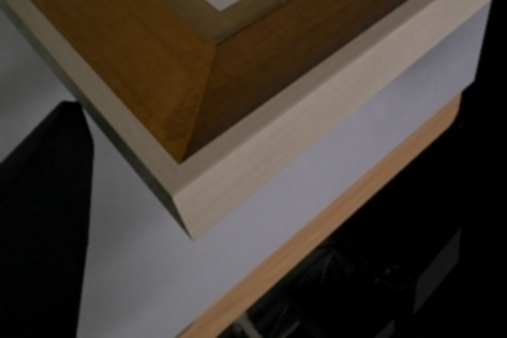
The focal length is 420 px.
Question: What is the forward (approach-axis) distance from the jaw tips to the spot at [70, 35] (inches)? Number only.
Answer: 0.3

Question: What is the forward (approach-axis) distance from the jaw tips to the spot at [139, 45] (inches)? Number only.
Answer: 0.4

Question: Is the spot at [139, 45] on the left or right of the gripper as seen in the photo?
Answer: left

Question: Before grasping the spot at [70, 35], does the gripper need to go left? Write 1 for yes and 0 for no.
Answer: 1

